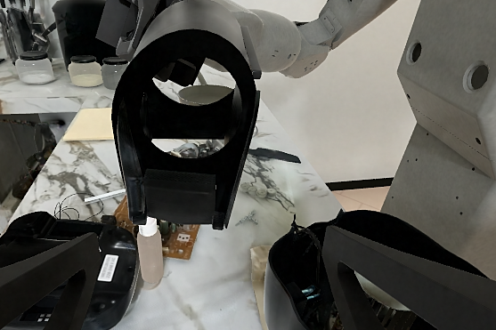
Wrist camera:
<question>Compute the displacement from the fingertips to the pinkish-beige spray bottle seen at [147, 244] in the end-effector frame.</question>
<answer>Left by 8.2 cm; down by 16.9 cm; forward by 22.3 cm</answer>
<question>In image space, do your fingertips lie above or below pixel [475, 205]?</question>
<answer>Below</answer>
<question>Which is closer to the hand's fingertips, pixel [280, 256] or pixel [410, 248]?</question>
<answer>Pixel [280, 256]</answer>
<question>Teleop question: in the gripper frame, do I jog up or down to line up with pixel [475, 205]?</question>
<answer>Down</answer>
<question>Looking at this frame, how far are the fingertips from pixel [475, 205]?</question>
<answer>41.9 cm</answer>
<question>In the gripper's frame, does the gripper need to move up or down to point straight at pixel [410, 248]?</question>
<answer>Down</answer>
